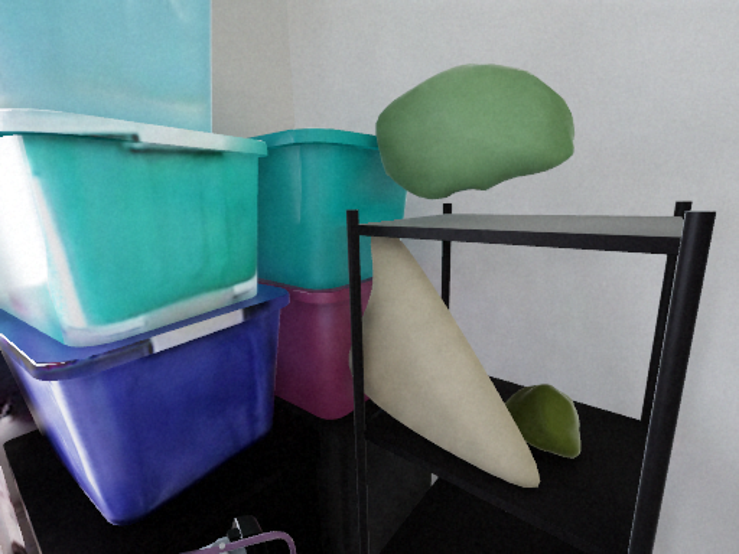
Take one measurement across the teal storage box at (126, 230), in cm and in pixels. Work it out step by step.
True span ≈ 28.1 cm
Edges: (118, 340), (134, 122)
Apparent span = √((134 − 118)² + (340 − 122)²) = 219 px
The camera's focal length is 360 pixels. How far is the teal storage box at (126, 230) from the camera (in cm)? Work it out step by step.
Distance from the camera = focal length × true span / apparent span = 360 × 28.1 / 219 = 46.2 cm
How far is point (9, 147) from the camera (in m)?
0.396
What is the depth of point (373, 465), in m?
0.843
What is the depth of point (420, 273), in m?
0.598
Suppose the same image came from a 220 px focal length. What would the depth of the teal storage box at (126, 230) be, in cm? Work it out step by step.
Distance from the camera = focal length × true span / apparent span = 220 × 28.1 / 219 = 28.2 cm
